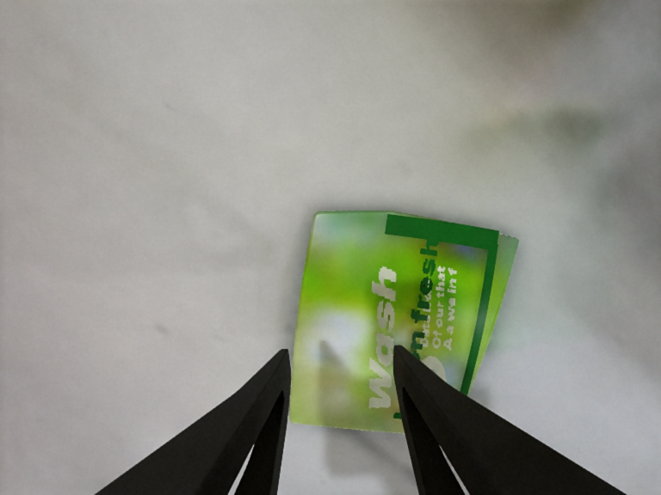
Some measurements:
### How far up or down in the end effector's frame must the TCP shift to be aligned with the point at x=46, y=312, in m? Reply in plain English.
Move the gripper 0.020 m down.

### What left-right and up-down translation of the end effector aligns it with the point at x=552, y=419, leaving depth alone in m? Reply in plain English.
Go 0.143 m right and 0.091 m down.

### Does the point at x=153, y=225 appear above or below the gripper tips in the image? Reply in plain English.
In the image, the point at x=153, y=225 is above the gripper tips.

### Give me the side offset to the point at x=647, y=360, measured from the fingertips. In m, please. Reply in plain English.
My estimate is 0.197 m right.

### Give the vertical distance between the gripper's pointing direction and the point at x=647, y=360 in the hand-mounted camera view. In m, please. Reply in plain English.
Nudge it 0.047 m down.

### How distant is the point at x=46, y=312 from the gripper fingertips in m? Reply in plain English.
It measures 0.198 m.

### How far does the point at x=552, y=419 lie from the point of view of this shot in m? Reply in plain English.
It's 0.182 m away.

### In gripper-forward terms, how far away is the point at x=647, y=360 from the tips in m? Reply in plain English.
0.052 m or so.

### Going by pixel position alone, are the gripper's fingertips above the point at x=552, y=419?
Yes.

